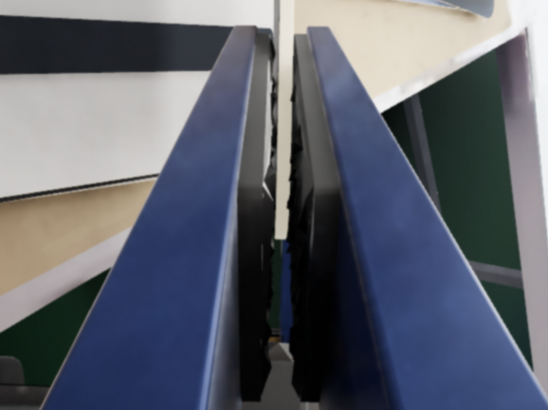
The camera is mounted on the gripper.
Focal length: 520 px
In camera coordinates, pixel (x=77, y=136) has a depth of 0.309m.
Along the camera's viewing axis, pixel (x=218, y=289) is 0.028m out.
Ranking pixel (x=89, y=140) and pixel (x=356, y=7) by depth, the farther comes out as pixel (x=356, y=7).
The distance from the camera to pixel (x=4, y=398) comes out to 0.783m.
The direct distance between pixel (x=89, y=140) and pixel (x=218, y=289) works out to 0.309m.
